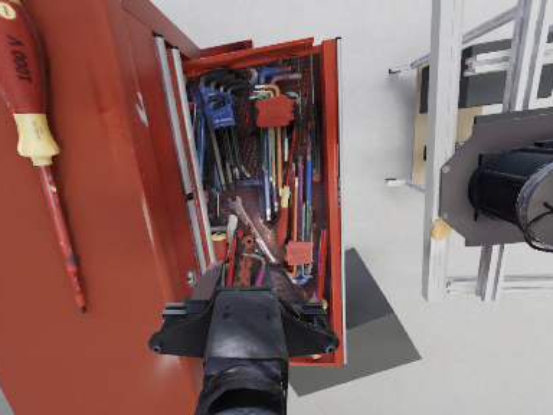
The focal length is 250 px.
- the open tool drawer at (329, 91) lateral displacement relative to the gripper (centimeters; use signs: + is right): 11
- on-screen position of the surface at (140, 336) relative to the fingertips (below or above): below
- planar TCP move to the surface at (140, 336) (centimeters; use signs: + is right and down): (-11, 9)
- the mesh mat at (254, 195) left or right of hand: right
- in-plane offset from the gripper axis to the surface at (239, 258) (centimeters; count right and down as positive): (-1, 10)
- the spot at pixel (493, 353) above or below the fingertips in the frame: below
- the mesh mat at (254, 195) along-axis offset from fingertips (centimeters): 22
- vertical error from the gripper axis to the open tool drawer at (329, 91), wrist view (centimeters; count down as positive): -16
